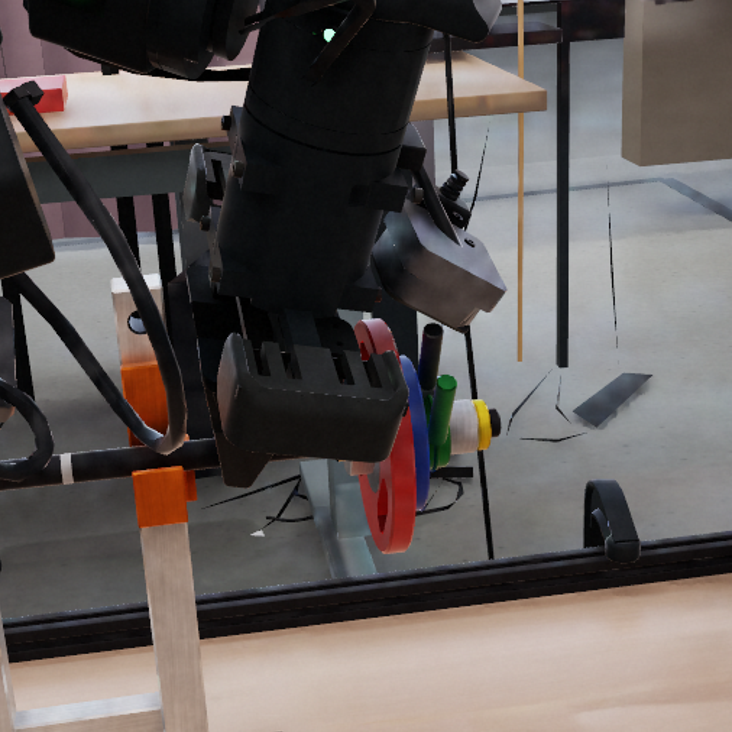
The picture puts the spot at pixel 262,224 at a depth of 0.475 m.
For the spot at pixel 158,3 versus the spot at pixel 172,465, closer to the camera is the spot at pixel 158,3.
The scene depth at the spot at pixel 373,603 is 0.826 m.
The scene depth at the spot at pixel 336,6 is 0.436 m.
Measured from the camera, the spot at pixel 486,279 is 0.509 m away.
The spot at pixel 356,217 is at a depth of 0.477 m.
